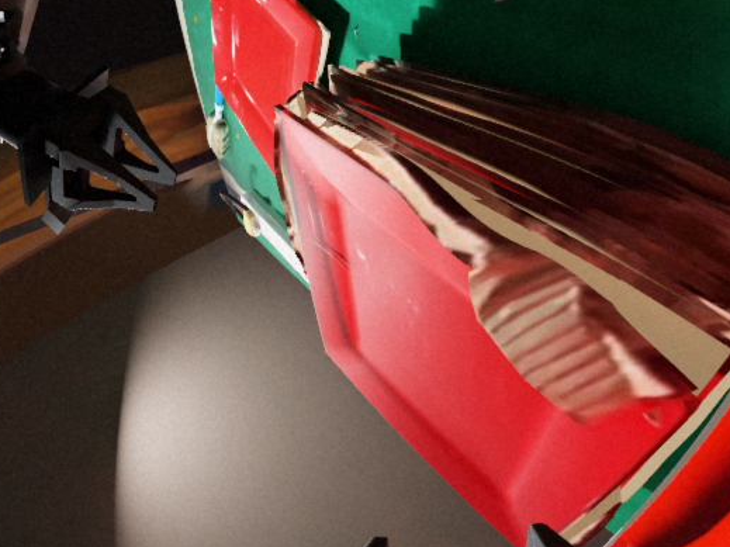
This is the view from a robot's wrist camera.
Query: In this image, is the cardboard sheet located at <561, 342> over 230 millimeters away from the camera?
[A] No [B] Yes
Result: [A] No
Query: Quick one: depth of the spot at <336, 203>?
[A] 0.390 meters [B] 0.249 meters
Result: [B] 0.249 meters
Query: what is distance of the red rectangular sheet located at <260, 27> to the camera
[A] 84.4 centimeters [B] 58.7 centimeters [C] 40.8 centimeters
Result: [C] 40.8 centimeters
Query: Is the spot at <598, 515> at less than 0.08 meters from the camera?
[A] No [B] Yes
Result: [A] No
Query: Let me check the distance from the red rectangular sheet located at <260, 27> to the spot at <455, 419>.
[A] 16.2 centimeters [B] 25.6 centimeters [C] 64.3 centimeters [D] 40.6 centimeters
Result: [D] 40.6 centimeters
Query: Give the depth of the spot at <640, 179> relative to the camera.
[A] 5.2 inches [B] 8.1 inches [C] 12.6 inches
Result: [A] 5.2 inches
